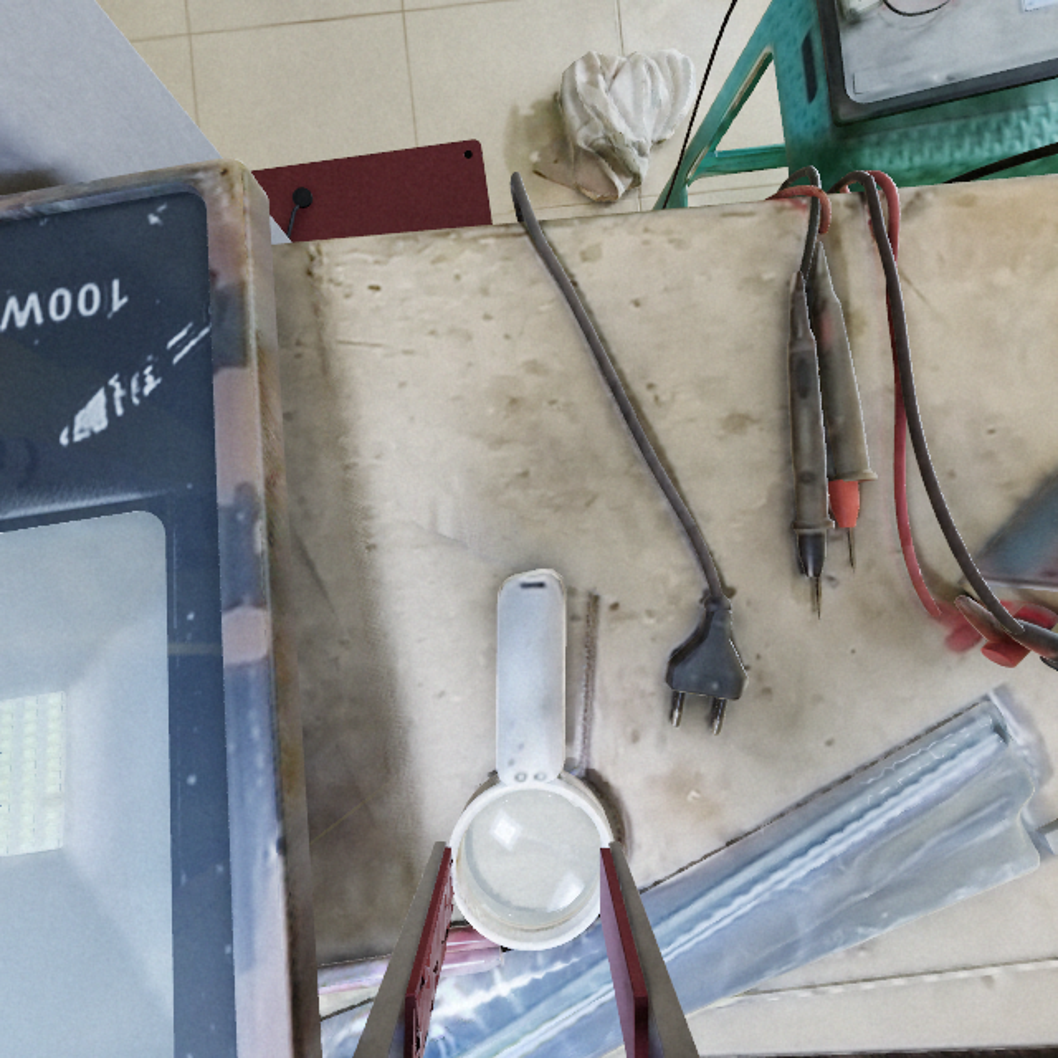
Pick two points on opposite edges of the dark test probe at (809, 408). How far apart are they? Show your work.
Real size ≈ 14.7 cm
Endpoints: (804, 284), (817, 604)
Size in the image = √((817 - 804)² + (604 - 284)²) = 320 px
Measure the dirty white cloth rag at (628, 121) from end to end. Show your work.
Real size ≈ 26.3 cm
Endpoints: (626, 56), (631, 188)
Size in the image = √((631 - 626)² + (188 - 56)²) = 132 px
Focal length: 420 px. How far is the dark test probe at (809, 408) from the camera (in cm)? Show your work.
Distance from the camera = focal length × real size / size in the image = 420 × 14.7 / 320 = 19.3 cm
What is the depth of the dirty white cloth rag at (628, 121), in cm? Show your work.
Distance from the camera = focal length × real size / size in the image = 420 × 26.3 / 132 = 83.7 cm
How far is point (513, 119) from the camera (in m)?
0.91
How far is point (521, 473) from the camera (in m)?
0.20
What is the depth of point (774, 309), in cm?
19.8
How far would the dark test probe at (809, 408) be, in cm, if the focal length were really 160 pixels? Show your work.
Distance from the camera = focal length × real size / size in the image = 160 × 14.7 / 320 = 7.3 cm
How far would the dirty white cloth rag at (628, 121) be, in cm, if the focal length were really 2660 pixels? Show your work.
Distance from the camera = focal length × real size / size in the image = 2660 × 26.3 / 132 = 530.0 cm
